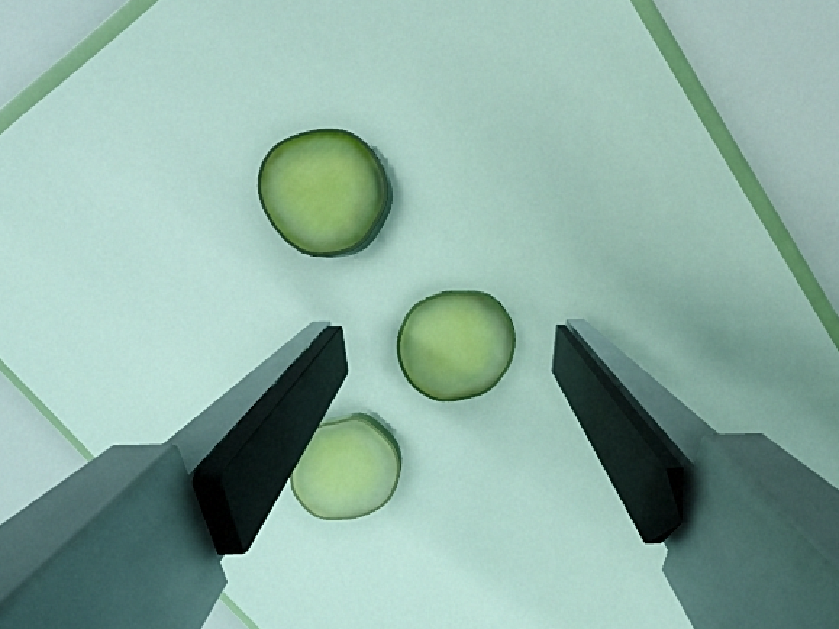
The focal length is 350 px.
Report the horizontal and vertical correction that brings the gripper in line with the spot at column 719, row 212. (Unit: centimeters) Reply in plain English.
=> 8 cm to the right and 3 cm up, roughly.
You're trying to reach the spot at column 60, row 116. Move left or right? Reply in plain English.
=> Left, as far as I can tell.
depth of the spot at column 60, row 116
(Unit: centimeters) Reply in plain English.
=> Estimated at 9 cm.
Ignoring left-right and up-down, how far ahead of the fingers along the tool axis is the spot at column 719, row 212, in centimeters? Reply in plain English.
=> 3 cm along the approach axis.
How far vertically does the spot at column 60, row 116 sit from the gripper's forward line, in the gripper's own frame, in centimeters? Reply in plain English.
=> Moving 5 cm up aligns it.
